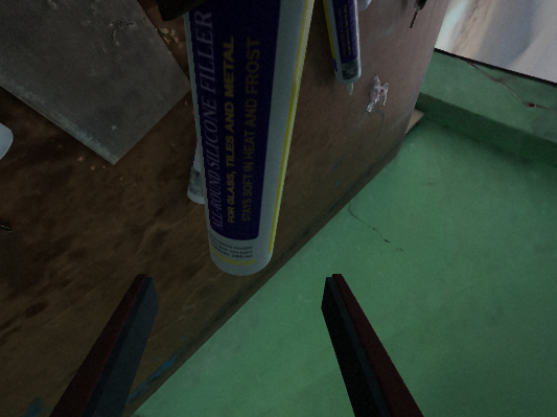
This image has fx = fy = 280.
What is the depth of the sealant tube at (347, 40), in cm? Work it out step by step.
Real span ≈ 4.7 cm
Edge pixels: (330, 42), (359, 40)
Span in pixels = √((359 − 330)² + (42 − 40)²) = 29 px
Depth = focal length × real span / span in pixels = 280 × 4.7 / 29 = 45.4 cm
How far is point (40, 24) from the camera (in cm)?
23.9
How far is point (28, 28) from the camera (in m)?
0.236
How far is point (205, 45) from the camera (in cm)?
9.7
